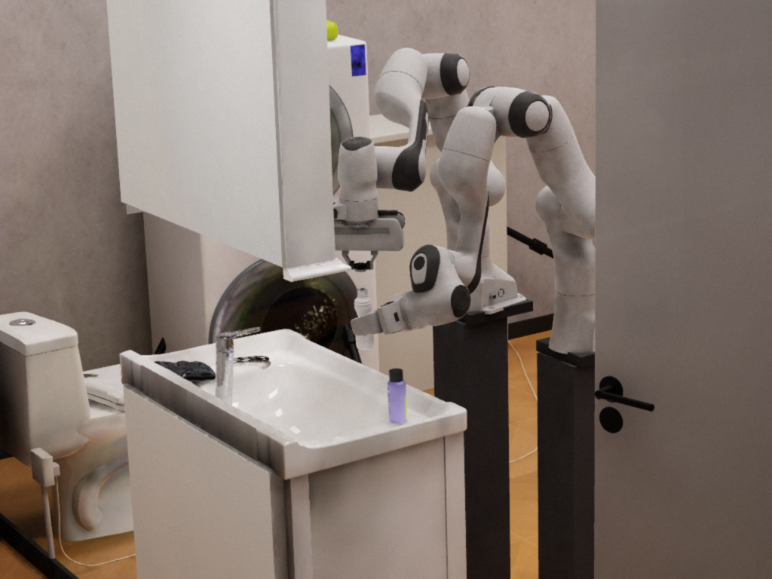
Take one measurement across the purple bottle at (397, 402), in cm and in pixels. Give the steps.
Real size ≈ 9.6 cm
Endpoints: (396, 382), (398, 423)
Size in pixels = √((398 - 396)² + (423 - 382)²) = 41 px
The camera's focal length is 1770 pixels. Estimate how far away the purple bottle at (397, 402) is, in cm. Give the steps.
Distance = focal length · real size / size in pixels = 1770 · 9.6 / 41 = 414.4 cm
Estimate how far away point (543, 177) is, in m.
4.103
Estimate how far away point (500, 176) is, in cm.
444.1
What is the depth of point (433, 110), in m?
4.415
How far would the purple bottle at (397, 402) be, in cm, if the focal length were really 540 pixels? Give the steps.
Distance = focal length · real size / size in pixels = 540 · 9.6 / 41 = 126.4 cm
